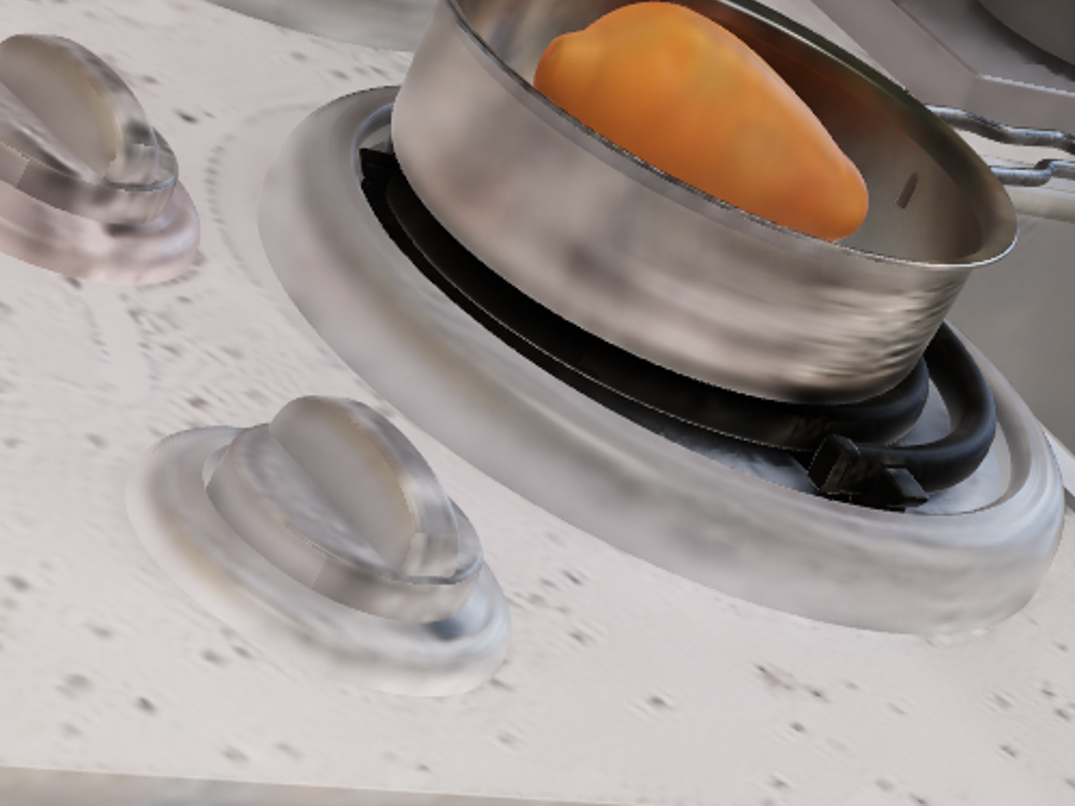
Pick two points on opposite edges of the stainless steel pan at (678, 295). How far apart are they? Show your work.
Physical span ≈ 8.7 cm
Edges: (412, 55), (960, 291)
Span in pixels = √((960 − 412)² + (291 − 55)²) = 597 px
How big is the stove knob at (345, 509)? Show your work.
Physical span ≈ 3.7 cm
Edges: (259, 423), (452, 616)
Span in pixels = √((452 − 259)² + (616 − 423)²) = 273 px
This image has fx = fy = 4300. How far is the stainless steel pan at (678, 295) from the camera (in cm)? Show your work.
Depth = focal length × physical span / span in pixels = 4300 × 8.7 / 597 = 62.7 cm
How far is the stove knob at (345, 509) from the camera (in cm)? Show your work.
Depth = focal length × physical span / span in pixels = 4300 × 3.7 / 273 = 58.3 cm
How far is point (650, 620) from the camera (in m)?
0.591
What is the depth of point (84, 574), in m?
0.537
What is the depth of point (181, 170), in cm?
66.5
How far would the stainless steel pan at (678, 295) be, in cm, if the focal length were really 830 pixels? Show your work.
Depth = focal length × physical span / span in pixels = 830 × 8.7 / 597 = 12.1 cm
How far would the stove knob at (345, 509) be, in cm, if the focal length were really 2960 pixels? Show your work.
Depth = focal length × physical span / span in pixels = 2960 × 3.7 / 273 = 40.1 cm
